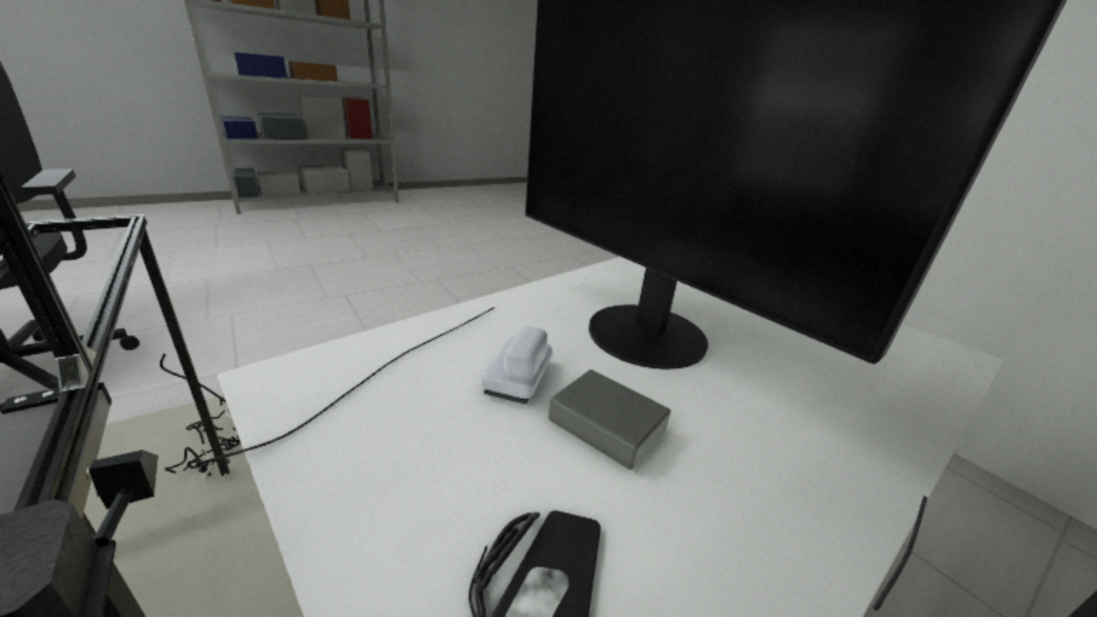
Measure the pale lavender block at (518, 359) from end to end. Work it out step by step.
Physical size ~ 10.4 cm
Endpoints: (500, 398), (535, 327)
Size in pixels = sqrt((535 - 500)**2 + (398 - 327)**2) = 79 px
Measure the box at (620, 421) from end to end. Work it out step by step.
Physical size ~ 12.4 cm
Endpoints: (564, 387), (655, 442)
Size in pixels = sqrt((655 - 564)**2 + (442 - 387)**2) = 106 px
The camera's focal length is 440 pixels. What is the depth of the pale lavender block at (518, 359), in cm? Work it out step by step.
Depth = focal length * physical size / size in pixels = 440 * 10.4 / 79 = 57.9 cm
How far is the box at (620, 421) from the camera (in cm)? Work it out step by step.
Depth = focal length * physical size / size in pixels = 440 * 12.4 / 106 = 51.5 cm
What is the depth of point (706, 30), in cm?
52.0
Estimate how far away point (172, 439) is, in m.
1.386
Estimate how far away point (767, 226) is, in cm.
52.1
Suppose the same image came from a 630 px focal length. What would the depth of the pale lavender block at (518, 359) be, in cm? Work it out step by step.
Depth = focal length * physical size / size in pixels = 630 * 10.4 / 79 = 82.9 cm
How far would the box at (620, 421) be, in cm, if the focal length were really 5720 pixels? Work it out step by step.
Depth = focal length * physical size / size in pixels = 5720 * 12.4 / 106 = 669.1 cm
